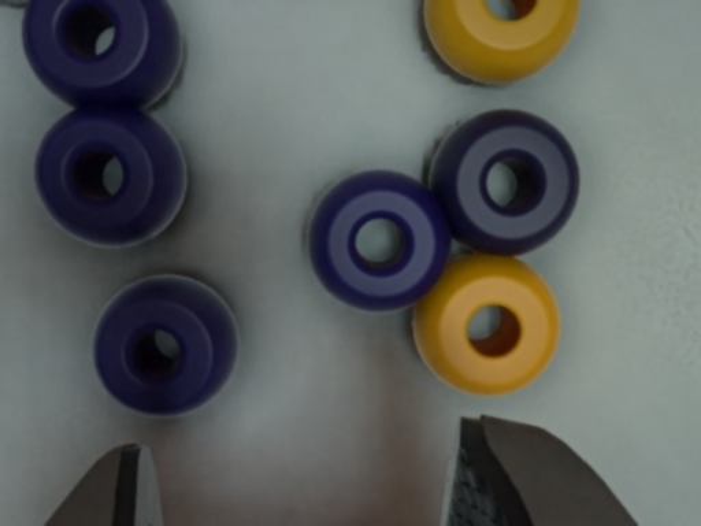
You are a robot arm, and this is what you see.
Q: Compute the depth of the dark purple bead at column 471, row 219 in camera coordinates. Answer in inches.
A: 5.3 in
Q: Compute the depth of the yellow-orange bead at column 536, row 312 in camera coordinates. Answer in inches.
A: 5.4 in
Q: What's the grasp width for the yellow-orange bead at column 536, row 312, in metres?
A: 0.028 m
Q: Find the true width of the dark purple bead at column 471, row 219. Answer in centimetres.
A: 2.8 cm
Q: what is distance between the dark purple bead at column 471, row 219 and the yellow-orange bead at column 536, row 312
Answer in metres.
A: 0.023 m
